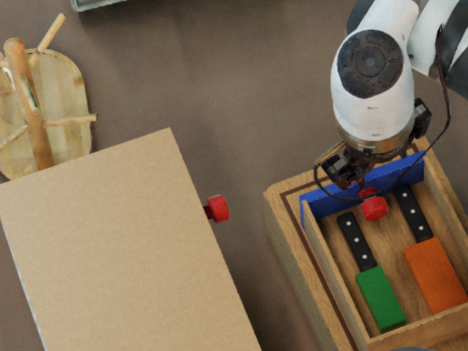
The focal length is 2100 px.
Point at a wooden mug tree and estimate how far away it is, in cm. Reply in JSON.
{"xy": [44, 124], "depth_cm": 267.2}
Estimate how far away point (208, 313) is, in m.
2.393
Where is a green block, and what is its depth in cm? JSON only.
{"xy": [369, 286], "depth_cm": 249.7}
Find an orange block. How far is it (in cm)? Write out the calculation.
Position in the image: (423, 255)
Opposite edges: (416, 284), (451, 267)
Span in the image = sqrt((451 - 416)^2 + (284 - 267)^2) = 39 px
Actual span: about 4.6 cm
Distance = focal length * actual span / span in the image = 2100 * 4.6 / 39 = 247.7 cm
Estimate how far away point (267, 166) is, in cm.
276.7
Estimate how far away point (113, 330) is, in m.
2.388
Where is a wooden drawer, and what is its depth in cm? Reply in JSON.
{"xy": [330, 348], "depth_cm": 256.1}
